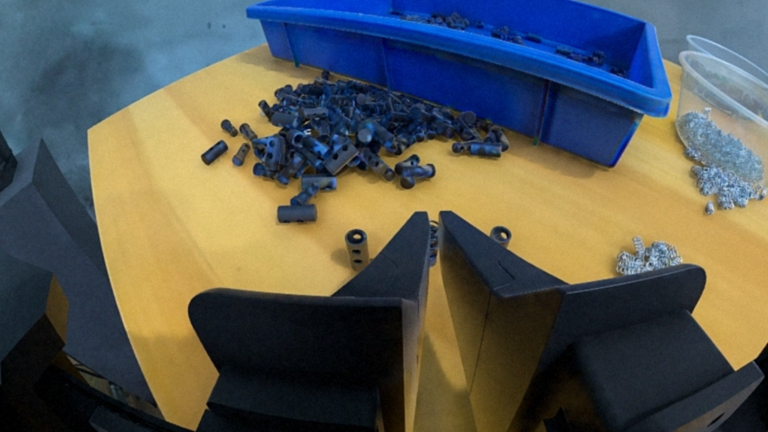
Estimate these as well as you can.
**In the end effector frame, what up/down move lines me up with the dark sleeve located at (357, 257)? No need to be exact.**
0.02 m down

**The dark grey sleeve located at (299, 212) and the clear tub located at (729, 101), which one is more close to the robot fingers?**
the dark grey sleeve

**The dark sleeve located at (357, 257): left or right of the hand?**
left

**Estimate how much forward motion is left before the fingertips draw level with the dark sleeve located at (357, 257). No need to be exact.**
approx. 0.01 m

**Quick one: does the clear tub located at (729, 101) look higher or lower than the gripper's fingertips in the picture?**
higher

